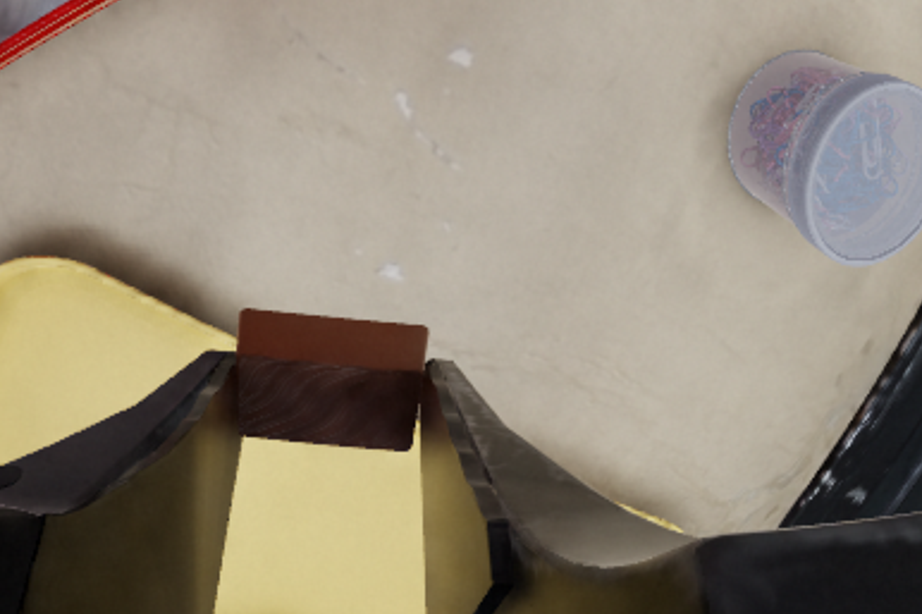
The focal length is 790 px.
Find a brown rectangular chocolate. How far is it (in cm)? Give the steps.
Pixel: (376, 400)
Endpoints: (236, 372), (419, 389)
Size in pixels = √((419 - 236)² + (389 - 372)²) = 184 px
Real size ≈ 3.2 cm
Distance from the camera = focal length × real size / size in pixels = 790 × 3.2 / 184 = 13.7 cm
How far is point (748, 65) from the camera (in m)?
0.240
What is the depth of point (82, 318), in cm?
24.1
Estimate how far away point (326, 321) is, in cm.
14.4
